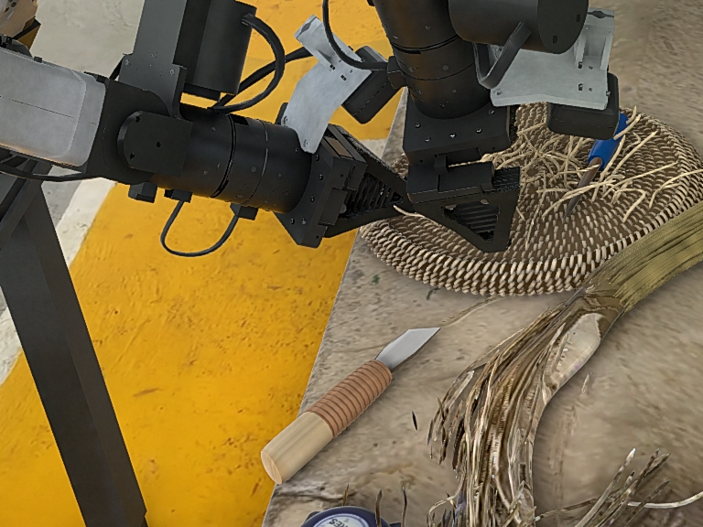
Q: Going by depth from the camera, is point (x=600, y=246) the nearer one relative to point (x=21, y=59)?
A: no
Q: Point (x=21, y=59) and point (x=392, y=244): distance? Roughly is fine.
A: 32 cm
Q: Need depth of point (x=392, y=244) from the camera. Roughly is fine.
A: 117 cm
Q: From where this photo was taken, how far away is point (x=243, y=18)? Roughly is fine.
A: 108 cm
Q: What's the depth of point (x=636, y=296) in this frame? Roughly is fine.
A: 107 cm
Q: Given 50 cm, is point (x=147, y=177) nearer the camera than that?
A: no
